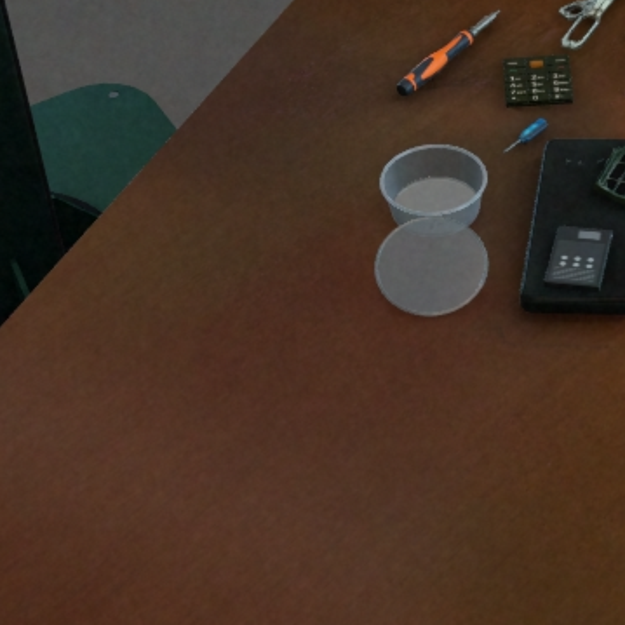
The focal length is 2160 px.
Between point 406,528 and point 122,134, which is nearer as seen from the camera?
point 406,528

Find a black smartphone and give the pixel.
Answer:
(554, 192)

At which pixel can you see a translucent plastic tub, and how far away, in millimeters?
[437, 220], 1400 millimeters

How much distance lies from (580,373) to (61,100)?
1.205 meters

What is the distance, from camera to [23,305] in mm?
1418

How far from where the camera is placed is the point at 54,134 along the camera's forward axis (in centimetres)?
236.6

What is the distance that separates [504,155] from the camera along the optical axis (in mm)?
1479

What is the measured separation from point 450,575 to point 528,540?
51 millimetres

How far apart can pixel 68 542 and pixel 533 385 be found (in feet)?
0.974

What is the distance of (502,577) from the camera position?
3.988 feet

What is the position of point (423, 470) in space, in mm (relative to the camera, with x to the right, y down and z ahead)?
(66, 94, 1279)

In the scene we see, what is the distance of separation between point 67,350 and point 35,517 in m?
0.140

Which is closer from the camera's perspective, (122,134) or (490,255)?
(490,255)

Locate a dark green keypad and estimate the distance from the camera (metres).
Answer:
[549, 79], 1.528 metres

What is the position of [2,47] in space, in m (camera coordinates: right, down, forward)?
(-0.283, -0.242, 1.979)

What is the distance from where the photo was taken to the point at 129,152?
7.650 ft

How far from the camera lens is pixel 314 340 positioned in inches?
53.85

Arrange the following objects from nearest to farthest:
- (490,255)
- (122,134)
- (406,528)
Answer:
(406,528)
(490,255)
(122,134)

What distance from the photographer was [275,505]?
127.1 centimetres

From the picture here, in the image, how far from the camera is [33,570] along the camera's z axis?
1.254 m
